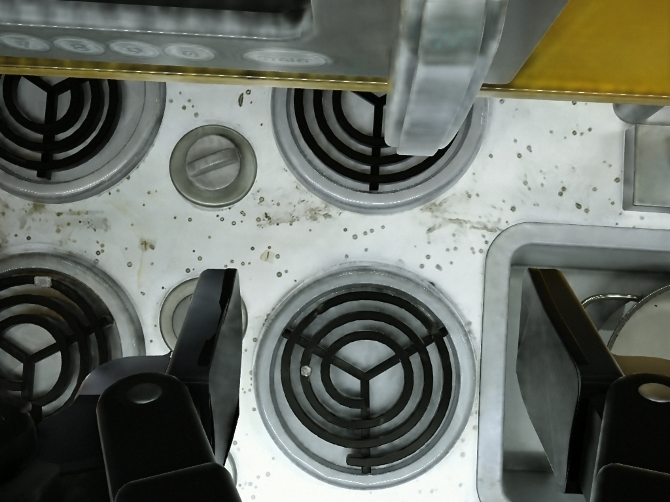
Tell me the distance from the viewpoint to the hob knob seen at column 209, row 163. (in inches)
18.9 inches
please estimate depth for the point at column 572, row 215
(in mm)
495 millimeters
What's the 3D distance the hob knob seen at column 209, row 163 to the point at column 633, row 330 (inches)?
12.2 inches
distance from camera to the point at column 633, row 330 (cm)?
55.4 centimeters
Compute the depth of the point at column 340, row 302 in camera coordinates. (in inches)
18.7 inches
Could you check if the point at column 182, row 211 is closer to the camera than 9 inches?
no
